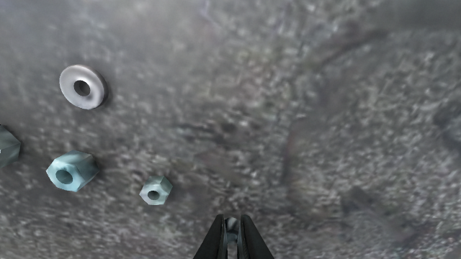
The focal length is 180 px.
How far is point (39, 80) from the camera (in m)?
0.080
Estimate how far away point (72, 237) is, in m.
0.113
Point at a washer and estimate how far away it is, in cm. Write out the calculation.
Position in the image: (68, 78)
Opposite edges: (60, 87), (107, 87)
Size in pixels = 107 - 60 = 47 px
True size: about 1.9 cm
Depth = focal length * true size / size in pixels = 180 * 1.9 / 47 = 7.3 cm
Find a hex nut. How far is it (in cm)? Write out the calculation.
Position in the image: (67, 177)
Opposite edges: (61, 155), (84, 184)
Size in pixels = sqrt((84 - 61)^2 + (184 - 155)^2) = 37 px
True size: about 1.7 cm
Depth = focal length * true size / size in pixels = 180 * 1.7 / 37 = 8.3 cm
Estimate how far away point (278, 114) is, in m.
0.086
